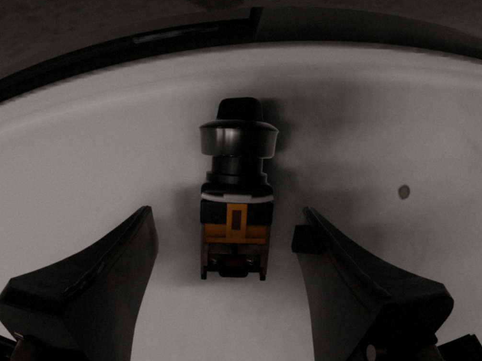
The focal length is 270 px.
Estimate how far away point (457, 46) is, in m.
0.139
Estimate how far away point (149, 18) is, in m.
0.066
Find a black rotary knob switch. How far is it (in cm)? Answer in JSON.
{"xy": [235, 167], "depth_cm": 10.4}
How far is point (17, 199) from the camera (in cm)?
13.1
